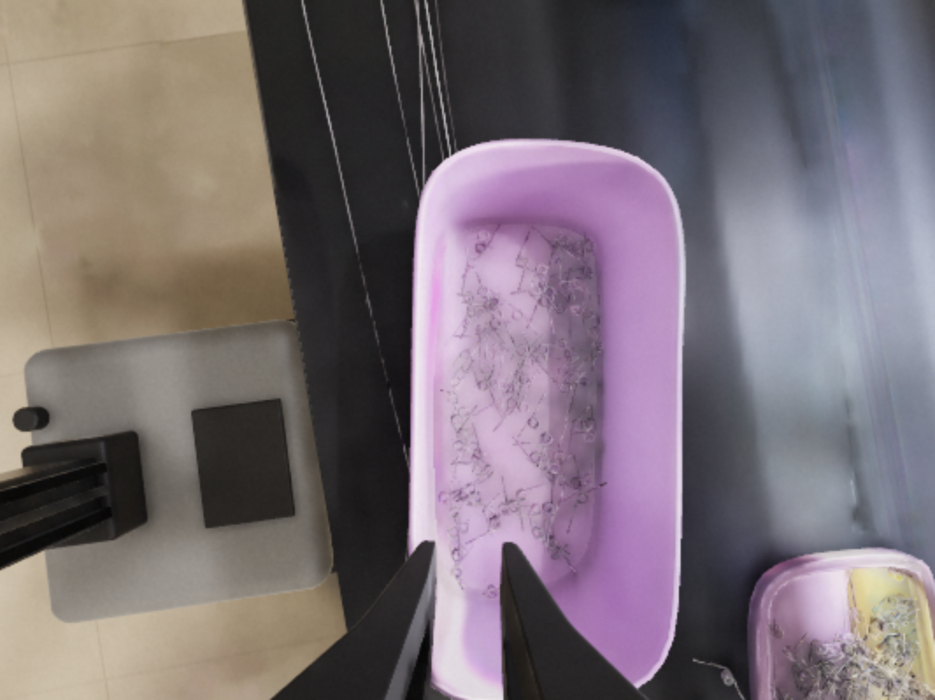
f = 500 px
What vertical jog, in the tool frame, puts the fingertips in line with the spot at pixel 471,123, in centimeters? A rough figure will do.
10 cm up.
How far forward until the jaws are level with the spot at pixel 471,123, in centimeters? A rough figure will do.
12 cm.
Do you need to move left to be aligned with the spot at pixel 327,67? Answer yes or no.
Yes.
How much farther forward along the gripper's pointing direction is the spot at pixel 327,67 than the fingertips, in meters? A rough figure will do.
0.12 m.
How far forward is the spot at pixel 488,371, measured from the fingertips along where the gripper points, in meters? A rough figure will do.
0.08 m.
